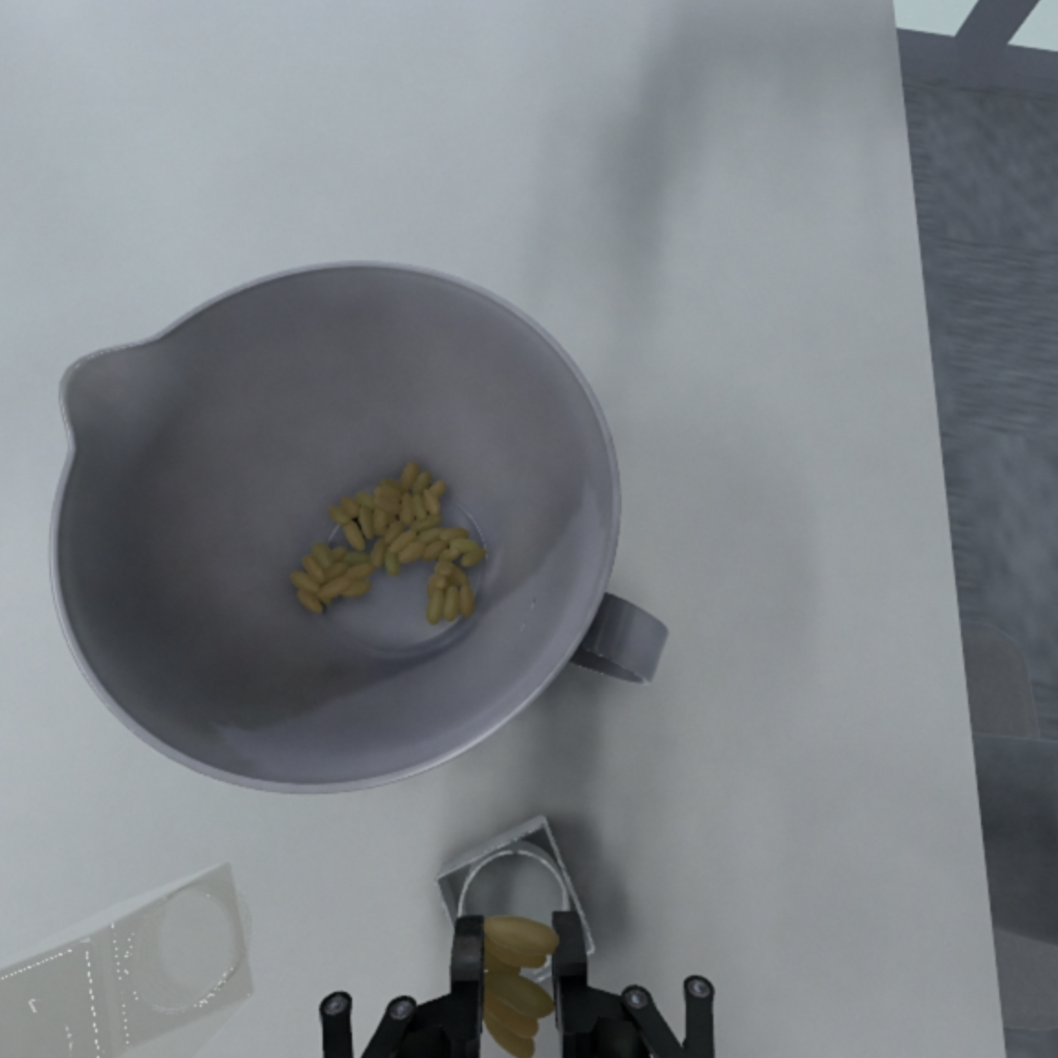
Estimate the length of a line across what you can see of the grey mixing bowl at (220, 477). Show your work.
Actual size ≈ 21.0 cm
Edge pixels: (59, 619), (610, 435)
Size in pixels = sqrt((610 - 59)^2 + (619 - 435)^2) = 581 px
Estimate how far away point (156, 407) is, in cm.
25.3
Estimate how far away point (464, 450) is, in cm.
34.1
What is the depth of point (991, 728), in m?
0.787
